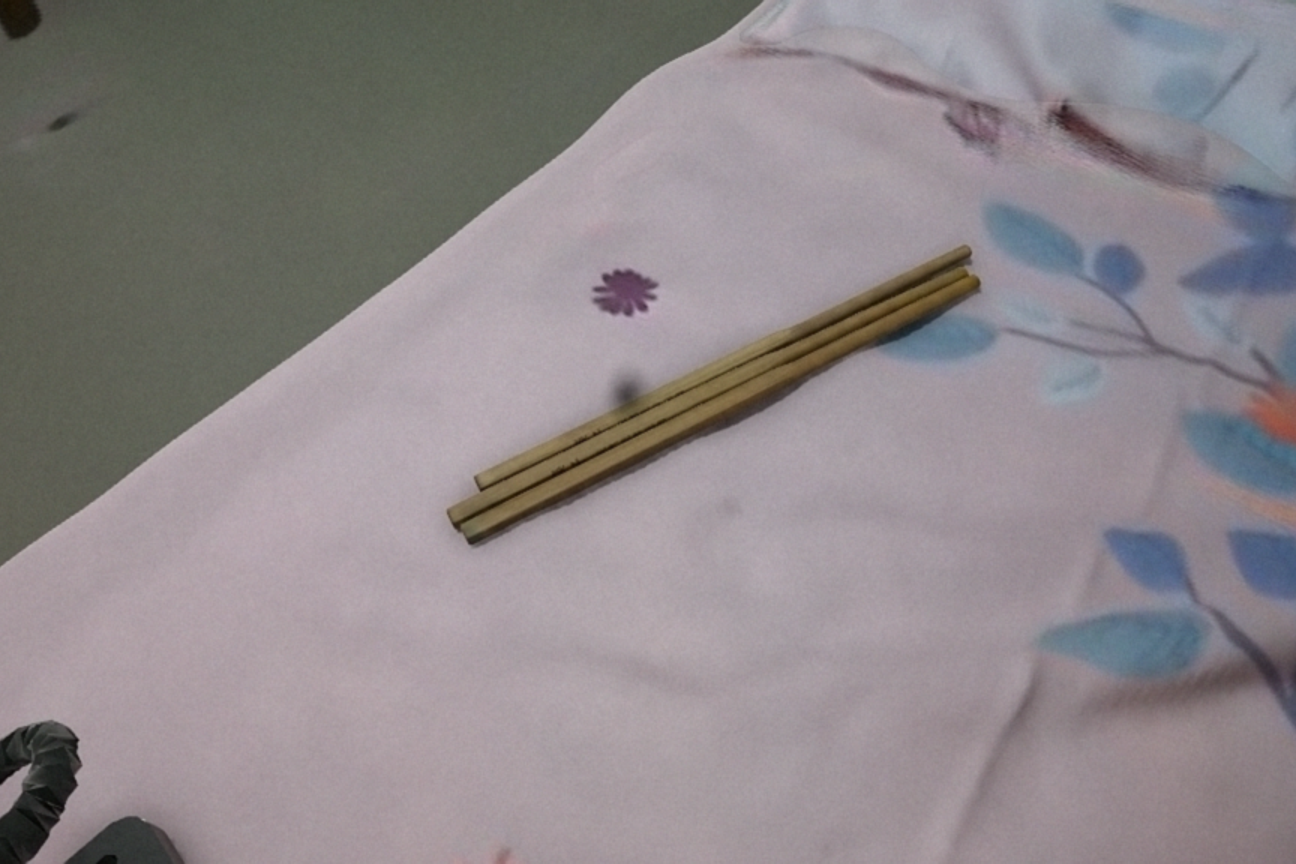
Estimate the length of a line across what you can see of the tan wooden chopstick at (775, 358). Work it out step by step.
Actual size: about 21.4 cm
Opposite edges: (450, 519), (961, 267)
Apparent size = sqrt((961 - 450)^2 + (519 - 267)^2) = 570 px
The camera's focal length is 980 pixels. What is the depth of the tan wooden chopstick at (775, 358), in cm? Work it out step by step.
Depth = focal length * actual size / apparent size = 980 * 21.4 / 570 = 36.8 cm
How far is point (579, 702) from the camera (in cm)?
30.8
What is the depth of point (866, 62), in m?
0.455
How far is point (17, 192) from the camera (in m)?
1.312
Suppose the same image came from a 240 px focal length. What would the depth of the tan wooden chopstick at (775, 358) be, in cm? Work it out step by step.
Depth = focal length * actual size / apparent size = 240 * 21.4 / 570 = 9.0 cm
